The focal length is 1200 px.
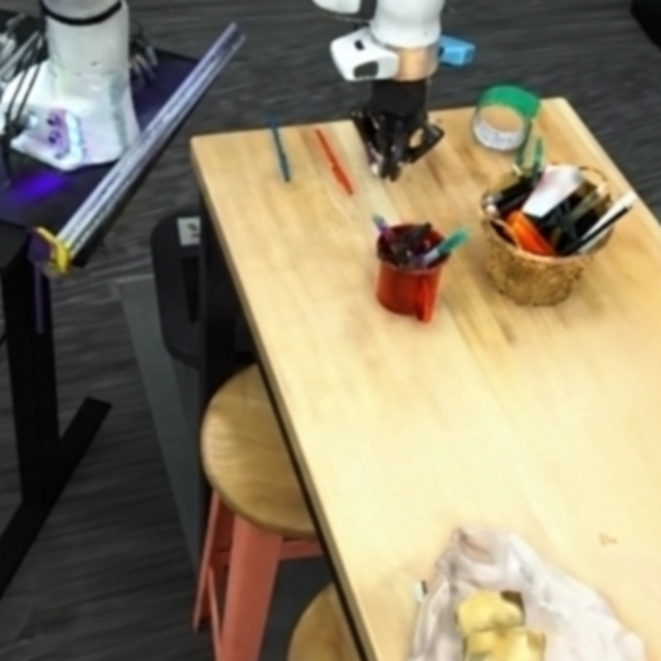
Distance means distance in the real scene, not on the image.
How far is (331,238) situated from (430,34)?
1.002 ft

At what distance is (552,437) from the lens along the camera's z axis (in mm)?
1361

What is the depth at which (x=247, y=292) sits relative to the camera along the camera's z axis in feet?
4.907

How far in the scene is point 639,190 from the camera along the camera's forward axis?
3.380m

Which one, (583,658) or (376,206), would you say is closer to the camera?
(583,658)

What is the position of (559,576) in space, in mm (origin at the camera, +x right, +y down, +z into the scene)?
(224, 240, 1180)

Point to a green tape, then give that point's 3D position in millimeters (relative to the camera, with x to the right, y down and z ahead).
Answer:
(499, 141), at (251, -279, 1762)

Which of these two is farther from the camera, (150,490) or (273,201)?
(150,490)

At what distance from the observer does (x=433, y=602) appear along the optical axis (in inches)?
45.64

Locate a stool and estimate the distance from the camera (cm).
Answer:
[257, 528], 167.2 cm

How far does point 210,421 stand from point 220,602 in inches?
27.99

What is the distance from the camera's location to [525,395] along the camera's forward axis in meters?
1.404

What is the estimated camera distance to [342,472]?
4.283 feet

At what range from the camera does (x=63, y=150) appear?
1761mm

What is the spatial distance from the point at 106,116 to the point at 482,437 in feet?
2.464

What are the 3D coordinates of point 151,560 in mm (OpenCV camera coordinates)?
(-346, 446, 2398)

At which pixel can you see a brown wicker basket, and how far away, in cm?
[538, 279], 146.9 cm

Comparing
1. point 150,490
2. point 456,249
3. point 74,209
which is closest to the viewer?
point 456,249

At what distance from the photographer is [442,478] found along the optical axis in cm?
130.8

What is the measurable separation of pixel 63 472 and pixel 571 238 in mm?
1406
